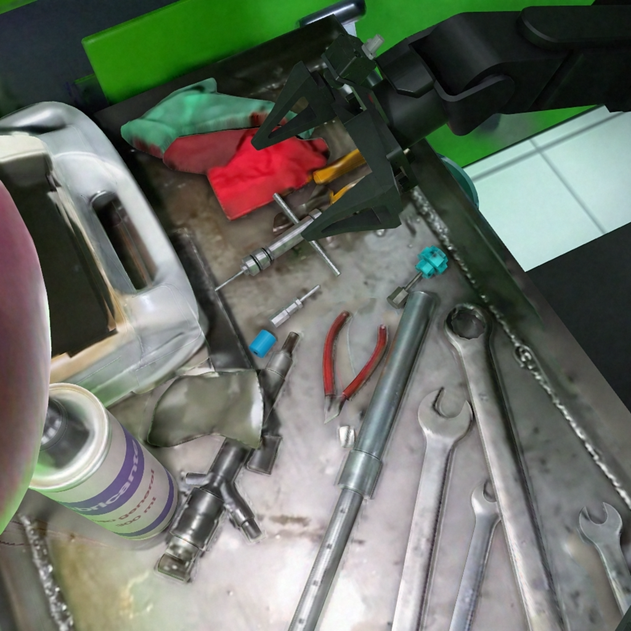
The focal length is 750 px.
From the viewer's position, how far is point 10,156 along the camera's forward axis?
0.674 meters

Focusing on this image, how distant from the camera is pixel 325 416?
0.649 meters

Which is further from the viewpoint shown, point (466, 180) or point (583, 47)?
point (466, 180)

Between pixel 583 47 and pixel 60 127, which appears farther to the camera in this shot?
pixel 60 127

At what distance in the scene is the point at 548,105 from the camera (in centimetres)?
64.3

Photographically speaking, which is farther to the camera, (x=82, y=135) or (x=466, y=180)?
(x=466, y=180)

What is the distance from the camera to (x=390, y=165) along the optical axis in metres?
0.560

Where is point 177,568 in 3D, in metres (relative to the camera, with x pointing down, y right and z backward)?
(0.196, -0.107, -0.578)

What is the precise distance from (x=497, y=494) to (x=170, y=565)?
266mm

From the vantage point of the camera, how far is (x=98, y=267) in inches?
24.05

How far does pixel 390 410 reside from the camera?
62.8cm

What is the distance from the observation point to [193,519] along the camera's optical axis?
1.936 feet

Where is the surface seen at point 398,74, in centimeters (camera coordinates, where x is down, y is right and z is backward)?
(-18.5, 6.4, -57.2)

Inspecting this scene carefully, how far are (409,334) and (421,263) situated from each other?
0.254 feet

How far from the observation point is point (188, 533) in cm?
58.6

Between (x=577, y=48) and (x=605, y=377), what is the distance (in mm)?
687

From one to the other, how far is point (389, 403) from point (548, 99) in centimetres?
29.4
